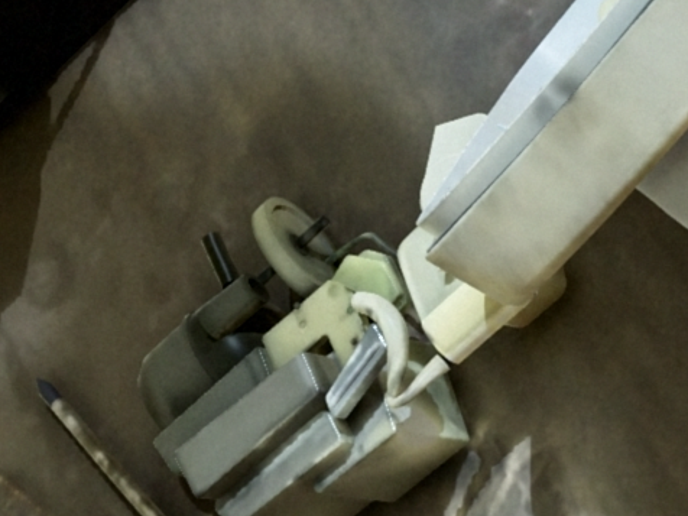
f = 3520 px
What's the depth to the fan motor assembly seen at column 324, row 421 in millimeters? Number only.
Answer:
1122
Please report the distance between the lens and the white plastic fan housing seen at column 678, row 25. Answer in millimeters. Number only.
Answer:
941
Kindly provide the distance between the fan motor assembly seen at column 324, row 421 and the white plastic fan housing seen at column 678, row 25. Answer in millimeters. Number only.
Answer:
235
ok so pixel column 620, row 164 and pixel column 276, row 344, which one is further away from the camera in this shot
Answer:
pixel column 276, row 344
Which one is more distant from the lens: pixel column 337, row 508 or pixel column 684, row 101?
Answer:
pixel column 337, row 508
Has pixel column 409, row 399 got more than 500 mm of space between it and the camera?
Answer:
yes
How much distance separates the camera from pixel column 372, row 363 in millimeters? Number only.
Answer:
1107
